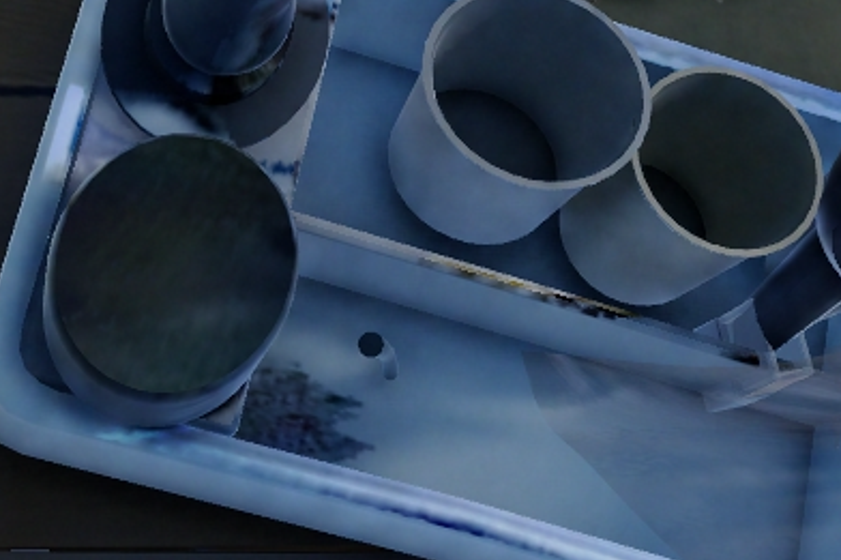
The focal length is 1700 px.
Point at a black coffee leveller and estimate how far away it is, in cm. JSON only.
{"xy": [121, 318], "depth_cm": 38.0}
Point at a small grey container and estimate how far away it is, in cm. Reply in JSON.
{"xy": [485, 172], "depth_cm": 43.0}
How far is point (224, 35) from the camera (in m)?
0.405
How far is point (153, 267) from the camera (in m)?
0.385
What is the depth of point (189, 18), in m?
0.408
